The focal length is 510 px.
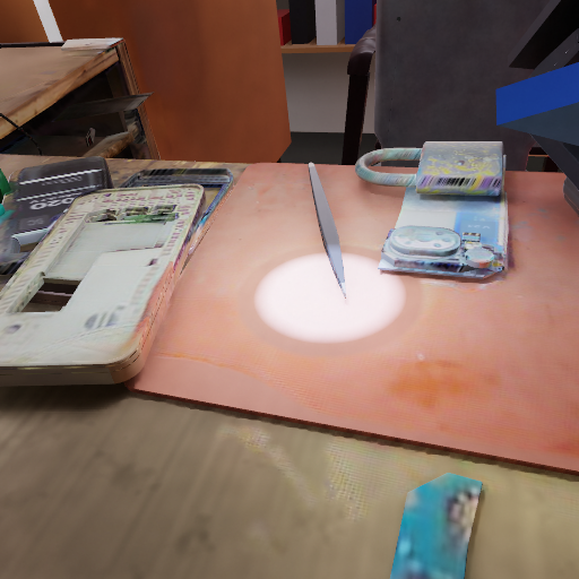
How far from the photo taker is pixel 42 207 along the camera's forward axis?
290 millimetres

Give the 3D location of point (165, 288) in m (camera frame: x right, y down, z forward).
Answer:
(-0.049, 0.000, 0.204)

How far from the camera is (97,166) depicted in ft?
1.10

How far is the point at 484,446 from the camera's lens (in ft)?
0.48

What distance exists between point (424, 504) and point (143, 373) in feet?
0.34

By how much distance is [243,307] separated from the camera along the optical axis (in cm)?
20.9

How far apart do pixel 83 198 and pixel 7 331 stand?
0.11 m

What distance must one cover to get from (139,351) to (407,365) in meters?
0.09

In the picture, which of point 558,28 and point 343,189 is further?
point 343,189

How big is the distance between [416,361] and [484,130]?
47.3 cm

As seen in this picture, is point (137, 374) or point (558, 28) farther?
point (558, 28)

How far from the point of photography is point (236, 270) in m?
0.23

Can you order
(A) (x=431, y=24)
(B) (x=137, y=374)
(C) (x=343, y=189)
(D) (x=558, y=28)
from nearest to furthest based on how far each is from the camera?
(B) (x=137, y=374), (D) (x=558, y=28), (C) (x=343, y=189), (A) (x=431, y=24)

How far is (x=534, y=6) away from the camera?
0.49 m

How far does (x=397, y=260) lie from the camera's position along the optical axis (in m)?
0.21

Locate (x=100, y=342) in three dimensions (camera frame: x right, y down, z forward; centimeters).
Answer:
(-6.6, 1.8, 17.9)

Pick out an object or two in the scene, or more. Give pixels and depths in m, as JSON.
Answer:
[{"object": "weathered padlock", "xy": [443, 172], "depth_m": 0.254}, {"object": "dark grey tweezers", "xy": [333, 240], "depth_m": 0.235}]

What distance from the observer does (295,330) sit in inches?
7.65
